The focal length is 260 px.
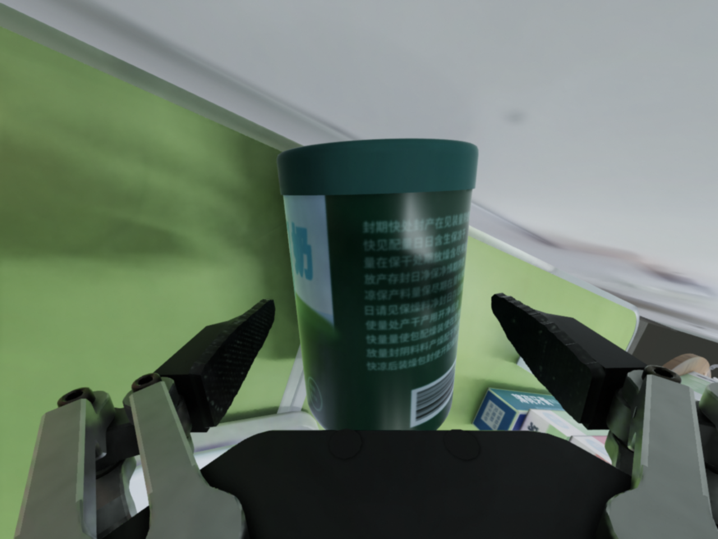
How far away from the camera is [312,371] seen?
0.149 meters

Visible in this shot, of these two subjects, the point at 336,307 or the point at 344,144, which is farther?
the point at 336,307

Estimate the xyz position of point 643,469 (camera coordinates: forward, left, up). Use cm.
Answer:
(3.5, -3.8, -2.7)

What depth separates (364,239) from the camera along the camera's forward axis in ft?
0.353

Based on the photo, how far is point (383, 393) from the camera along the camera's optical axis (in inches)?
5.16

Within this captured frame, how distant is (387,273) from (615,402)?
0.248 ft

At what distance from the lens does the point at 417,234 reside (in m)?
0.109

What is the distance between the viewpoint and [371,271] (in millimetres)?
112

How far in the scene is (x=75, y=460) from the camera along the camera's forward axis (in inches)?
1.55

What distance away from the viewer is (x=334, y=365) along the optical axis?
0.438 ft

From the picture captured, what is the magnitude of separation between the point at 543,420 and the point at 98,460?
367 millimetres

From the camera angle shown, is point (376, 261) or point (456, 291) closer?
point (376, 261)

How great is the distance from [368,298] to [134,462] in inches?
3.41

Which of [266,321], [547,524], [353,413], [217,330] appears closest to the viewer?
[547,524]

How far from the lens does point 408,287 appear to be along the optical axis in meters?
0.115

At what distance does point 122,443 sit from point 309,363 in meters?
0.093

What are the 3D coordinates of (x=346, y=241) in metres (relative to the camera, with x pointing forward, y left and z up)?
(0.110, 0.005, 0.012)
